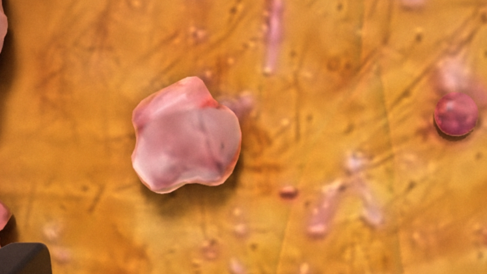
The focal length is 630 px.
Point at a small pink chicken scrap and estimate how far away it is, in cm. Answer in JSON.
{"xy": [191, 120], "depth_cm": 16.5}
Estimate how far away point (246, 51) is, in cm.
18.0
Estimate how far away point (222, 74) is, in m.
0.181
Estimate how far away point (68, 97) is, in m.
0.182
